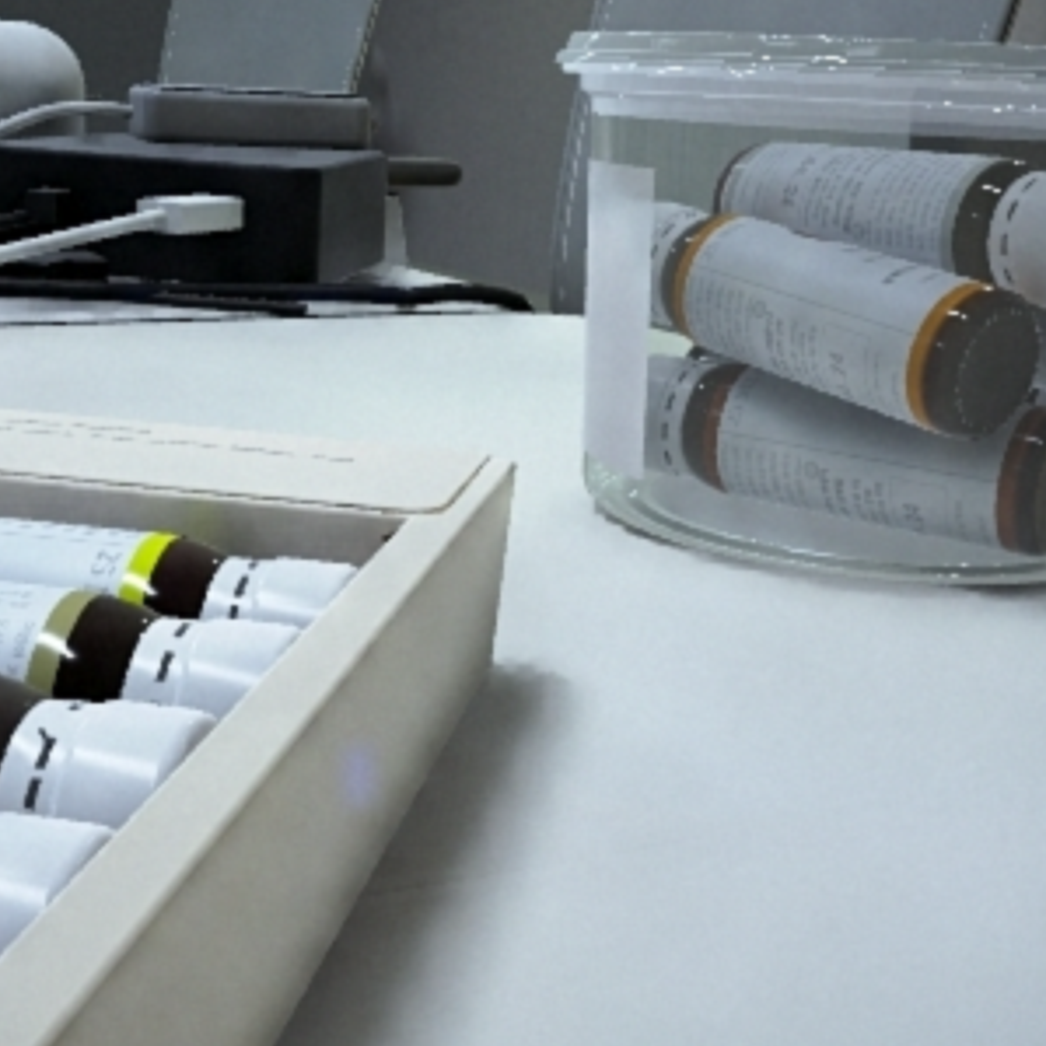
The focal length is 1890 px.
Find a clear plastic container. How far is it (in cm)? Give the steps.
Location: (739, 288)
Edge pixels: (898, 579), (922, 77)
Size in the image = sqrt((922 - 898)^2 + (579 - 77)^2) = 503 px
Physical size ≈ 7.4 cm
Depth = focal length * physical size / size in the image = 1890 * 7.4 / 503 = 27.8 cm
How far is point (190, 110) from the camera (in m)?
0.660
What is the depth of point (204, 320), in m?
0.536
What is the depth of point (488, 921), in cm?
17.1
